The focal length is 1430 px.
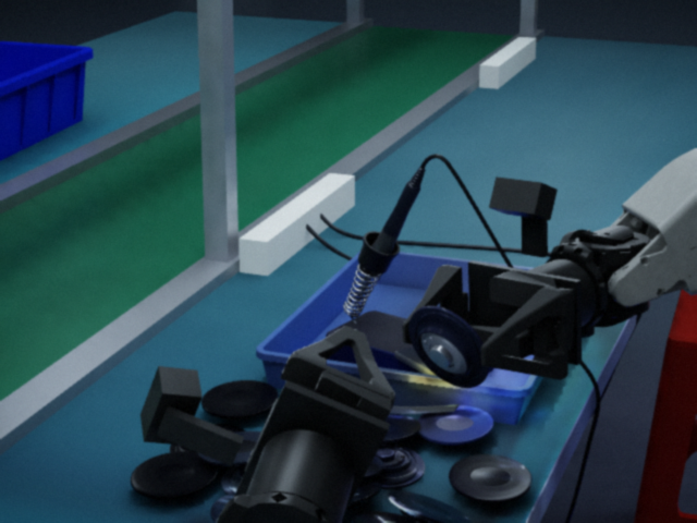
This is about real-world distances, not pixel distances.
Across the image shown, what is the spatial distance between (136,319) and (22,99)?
780 mm

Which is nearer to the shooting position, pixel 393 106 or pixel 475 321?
pixel 475 321

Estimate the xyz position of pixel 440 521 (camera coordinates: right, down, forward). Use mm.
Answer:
(70, 197, 1090)

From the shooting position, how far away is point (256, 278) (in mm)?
1678

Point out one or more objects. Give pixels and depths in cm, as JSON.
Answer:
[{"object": "soldering iron", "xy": [406, 195], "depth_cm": 137.2}, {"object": "speaker plate", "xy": [442, 329], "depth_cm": 102.2}]

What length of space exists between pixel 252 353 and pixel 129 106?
113.0 centimetres

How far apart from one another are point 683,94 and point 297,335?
137.6 centimetres

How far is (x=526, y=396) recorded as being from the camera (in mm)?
1292

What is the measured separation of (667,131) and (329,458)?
1.641 metres

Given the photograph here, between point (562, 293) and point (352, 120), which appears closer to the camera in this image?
point (562, 293)

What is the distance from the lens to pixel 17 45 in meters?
2.397

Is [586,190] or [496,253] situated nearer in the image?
[496,253]

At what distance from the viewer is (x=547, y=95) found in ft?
8.498

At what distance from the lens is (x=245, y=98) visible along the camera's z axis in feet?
8.433

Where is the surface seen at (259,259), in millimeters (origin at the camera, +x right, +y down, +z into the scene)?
(-104, -2, 1682)

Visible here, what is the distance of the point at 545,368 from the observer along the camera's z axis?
1.040 meters

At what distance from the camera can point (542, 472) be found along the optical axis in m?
1.225

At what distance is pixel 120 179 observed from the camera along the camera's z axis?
207.9 centimetres
